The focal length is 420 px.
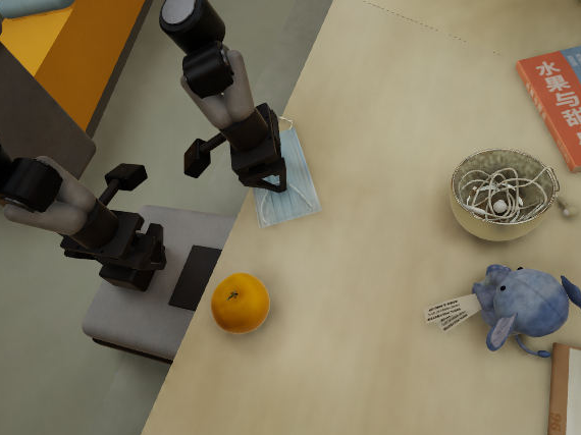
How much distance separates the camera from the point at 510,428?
17.12 inches

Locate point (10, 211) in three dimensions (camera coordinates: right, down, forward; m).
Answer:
(-0.309, -0.007, 0.462)

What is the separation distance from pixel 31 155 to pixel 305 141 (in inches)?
19.14

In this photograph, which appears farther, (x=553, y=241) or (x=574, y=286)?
(x=553, y=241)

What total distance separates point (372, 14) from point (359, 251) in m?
0.51

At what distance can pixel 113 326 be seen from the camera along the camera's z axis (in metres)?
1.24

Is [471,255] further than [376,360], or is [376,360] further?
[471,255]

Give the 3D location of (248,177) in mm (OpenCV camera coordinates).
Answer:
(-58, -55, 582)

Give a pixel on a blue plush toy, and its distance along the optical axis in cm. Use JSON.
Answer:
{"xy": [509, 290], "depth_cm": 42.7}

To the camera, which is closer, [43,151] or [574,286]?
[574,286]

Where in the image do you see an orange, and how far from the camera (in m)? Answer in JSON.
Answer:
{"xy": [244, 304], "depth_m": 0.507}

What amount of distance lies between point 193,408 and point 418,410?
265 mm

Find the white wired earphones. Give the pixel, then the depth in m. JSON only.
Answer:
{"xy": [498, 208], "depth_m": 0.533}

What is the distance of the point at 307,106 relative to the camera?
0.74m

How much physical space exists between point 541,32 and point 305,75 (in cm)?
39.3

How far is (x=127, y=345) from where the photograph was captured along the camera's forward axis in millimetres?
1227

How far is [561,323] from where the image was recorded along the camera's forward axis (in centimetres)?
41.1

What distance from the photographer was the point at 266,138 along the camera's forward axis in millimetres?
575

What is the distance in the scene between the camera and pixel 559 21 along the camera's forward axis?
705 mm

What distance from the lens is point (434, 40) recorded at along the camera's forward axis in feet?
2.46
